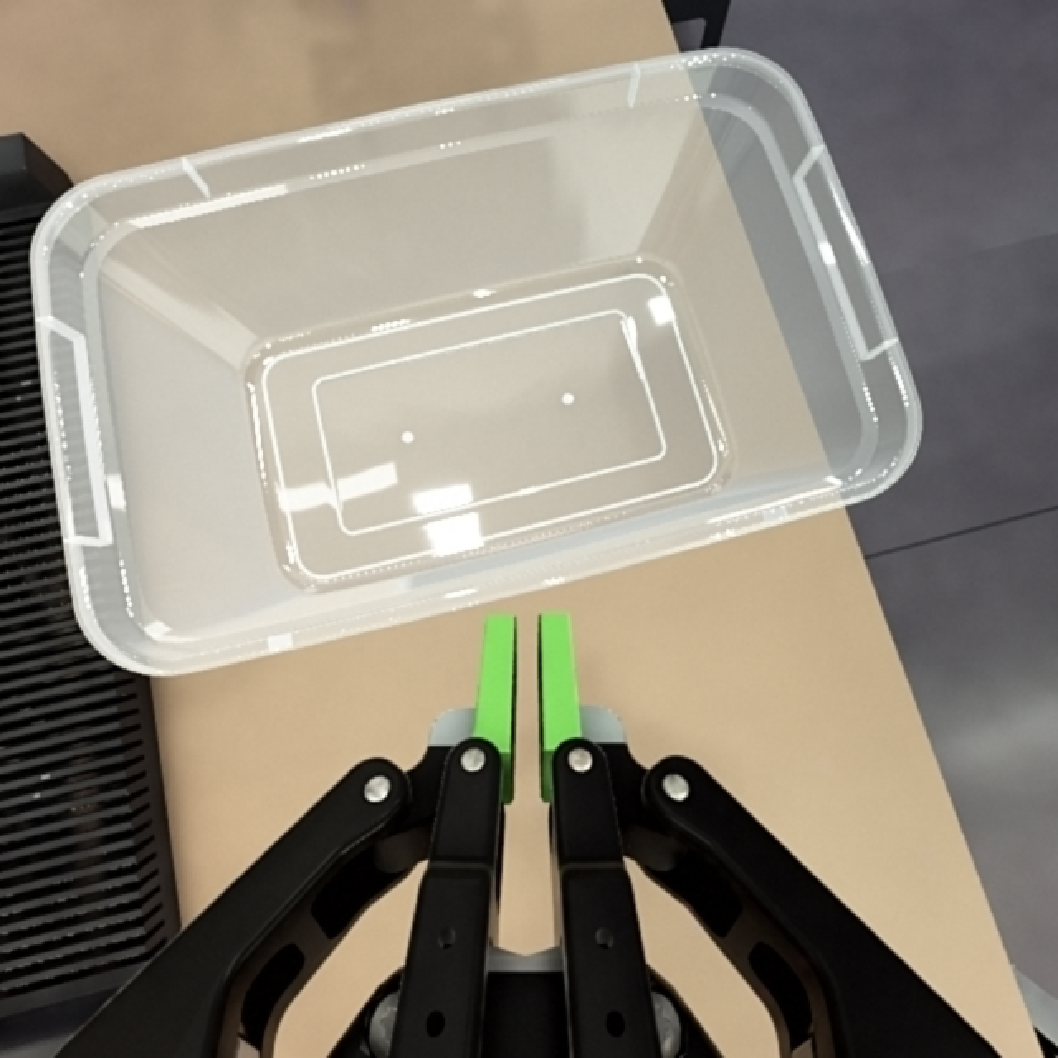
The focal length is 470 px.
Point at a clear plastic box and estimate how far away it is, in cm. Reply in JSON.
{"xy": [637, 222], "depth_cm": 27.7}
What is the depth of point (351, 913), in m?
0.095
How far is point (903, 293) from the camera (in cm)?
129.8
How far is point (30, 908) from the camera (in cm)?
23.0
